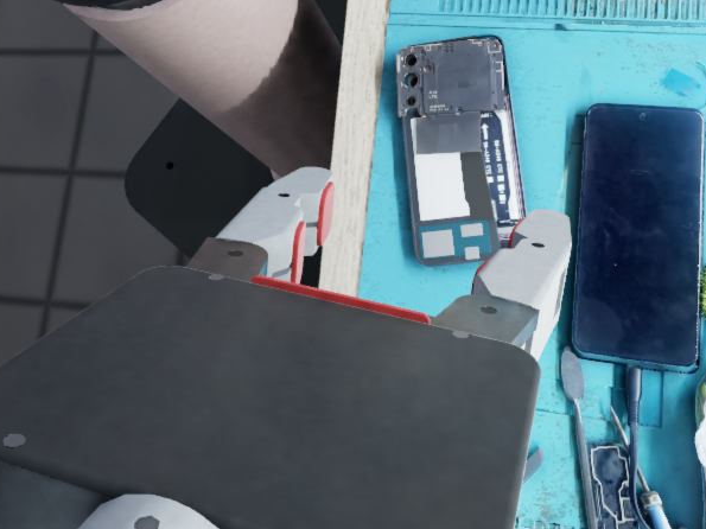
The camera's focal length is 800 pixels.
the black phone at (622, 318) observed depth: 484 mm
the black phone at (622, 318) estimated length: 160 mm
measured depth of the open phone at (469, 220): 526 mm
